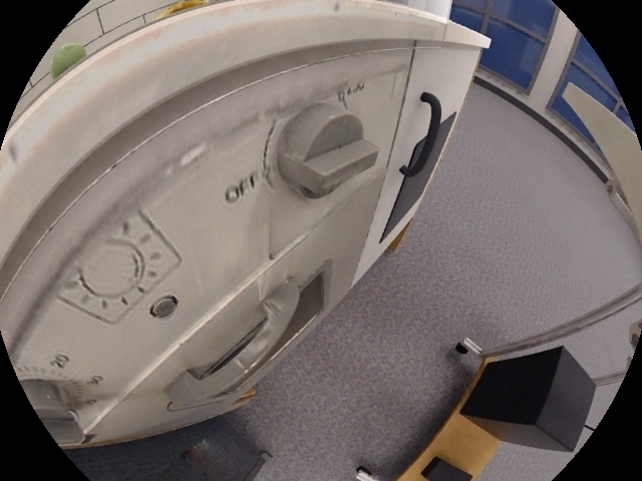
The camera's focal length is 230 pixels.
(1) So how far away from us is the toy oven door at (179, 376) in this picture in millimeters?
Solution: 114
(2) What is the distance between the camera and the oven knob at (319, 161) in millimeters?
Solution: 77
(3) Along the viewing direction, how far away is pixel (208, 434) in millimeters?
Solution: 328
(4) From where the camera stands, is pixel (459, 290) or pixel (390, 156) closer?
Solution: pixel (390, 156)
(5) Which lies at the greater depth: pixel (172, 377) or pixel (356, 436)?
Solution: pixel (356, 436)
(6) What's the depth to pixel (99, 367) in millimeters?
Solution: 58
(7) how far away is the toy oven door at (179, 376) from the oven knob at (319, 161)
In millimeters, please.
Solution: 156
(8) please estimate depth for pixel (419, 214)
In millimeters, please.
Solution: 801
